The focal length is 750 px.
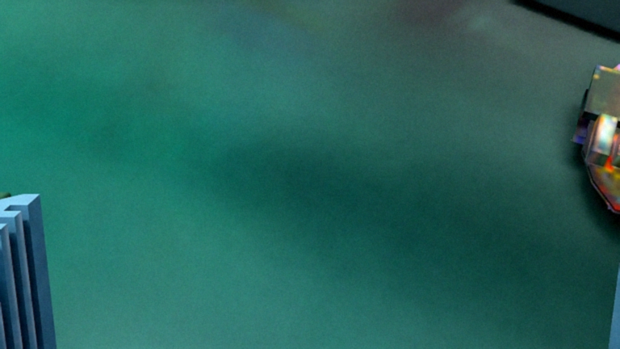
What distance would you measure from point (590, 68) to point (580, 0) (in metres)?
0.02

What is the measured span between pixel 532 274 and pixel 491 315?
0.57 inches

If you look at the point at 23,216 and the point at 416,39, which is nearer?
the point at 23,216

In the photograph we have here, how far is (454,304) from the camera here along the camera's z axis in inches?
6.62

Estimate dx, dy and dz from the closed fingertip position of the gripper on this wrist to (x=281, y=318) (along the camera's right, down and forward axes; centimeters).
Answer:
(-0.9, 1.8, 7.5)

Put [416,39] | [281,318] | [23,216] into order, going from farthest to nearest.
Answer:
1. [416,39]
2. [281,318]
3. [23,216]

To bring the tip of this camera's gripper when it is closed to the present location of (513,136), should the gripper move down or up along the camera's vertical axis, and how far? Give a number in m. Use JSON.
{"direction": "up", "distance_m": 0.024}

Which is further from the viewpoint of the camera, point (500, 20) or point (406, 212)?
point (500, 20)

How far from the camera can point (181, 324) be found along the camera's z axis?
6.57 inches

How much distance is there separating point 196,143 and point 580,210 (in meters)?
0.10

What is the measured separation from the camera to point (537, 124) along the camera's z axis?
0.633ft

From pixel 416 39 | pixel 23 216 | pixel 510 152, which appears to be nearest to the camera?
pixel 23 216

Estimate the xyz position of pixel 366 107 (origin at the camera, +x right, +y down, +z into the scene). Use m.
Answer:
(0.015, -0.018, 0.197)

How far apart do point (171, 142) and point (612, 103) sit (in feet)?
0.35

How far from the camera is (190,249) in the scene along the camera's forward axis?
0.579ft

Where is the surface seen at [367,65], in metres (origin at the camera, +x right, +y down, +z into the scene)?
(0.016, -0.030, 0.204)

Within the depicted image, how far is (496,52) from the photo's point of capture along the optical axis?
0.675 ft

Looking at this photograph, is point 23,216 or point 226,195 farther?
point 226,195

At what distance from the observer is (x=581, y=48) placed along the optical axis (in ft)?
0.68

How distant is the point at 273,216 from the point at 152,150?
3.7cm

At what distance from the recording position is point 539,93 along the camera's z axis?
19.8cm

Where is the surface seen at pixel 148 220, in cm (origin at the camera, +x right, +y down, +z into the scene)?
(-3.9, 1.1, 18.1)

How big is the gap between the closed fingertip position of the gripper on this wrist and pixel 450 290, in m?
0.08

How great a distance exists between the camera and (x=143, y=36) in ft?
0.69

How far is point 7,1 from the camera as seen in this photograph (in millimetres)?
219

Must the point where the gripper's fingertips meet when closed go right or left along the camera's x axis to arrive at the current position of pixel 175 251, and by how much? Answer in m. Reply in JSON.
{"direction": "left", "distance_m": 0.034}

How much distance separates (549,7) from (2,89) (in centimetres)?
15.5
